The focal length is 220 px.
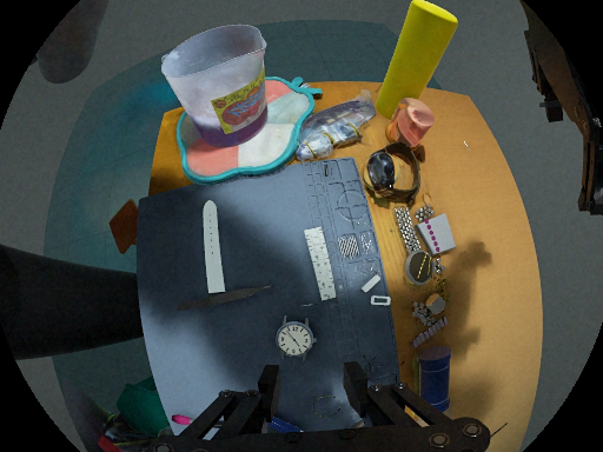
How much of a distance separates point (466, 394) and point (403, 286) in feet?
0.65

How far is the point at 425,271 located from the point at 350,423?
0.618ft

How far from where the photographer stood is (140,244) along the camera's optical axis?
216mm

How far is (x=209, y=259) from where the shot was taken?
20.9 cm

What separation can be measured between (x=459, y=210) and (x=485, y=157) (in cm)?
13.7

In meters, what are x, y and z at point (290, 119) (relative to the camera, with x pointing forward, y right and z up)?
(0.248, -0.014, 0.132)

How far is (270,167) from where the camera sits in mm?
229

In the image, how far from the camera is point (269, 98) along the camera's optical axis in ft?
0.85

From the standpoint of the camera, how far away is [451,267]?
0.694 ft

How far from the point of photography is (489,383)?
0.17 metres

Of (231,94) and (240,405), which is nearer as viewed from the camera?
(240,405)

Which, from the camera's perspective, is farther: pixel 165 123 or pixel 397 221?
pixel 165 123

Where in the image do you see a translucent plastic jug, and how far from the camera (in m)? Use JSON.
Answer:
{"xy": [231, 64], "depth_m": 0.137}

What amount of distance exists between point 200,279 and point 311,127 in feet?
0.71

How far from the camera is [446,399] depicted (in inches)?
5.52

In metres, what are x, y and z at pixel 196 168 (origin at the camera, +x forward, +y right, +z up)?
(0.230, -0.124, 0.067)

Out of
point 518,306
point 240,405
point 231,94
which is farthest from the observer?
point 518,306

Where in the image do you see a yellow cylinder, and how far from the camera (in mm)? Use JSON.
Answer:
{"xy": [425, 25], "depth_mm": 117}

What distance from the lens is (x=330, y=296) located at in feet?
0.66
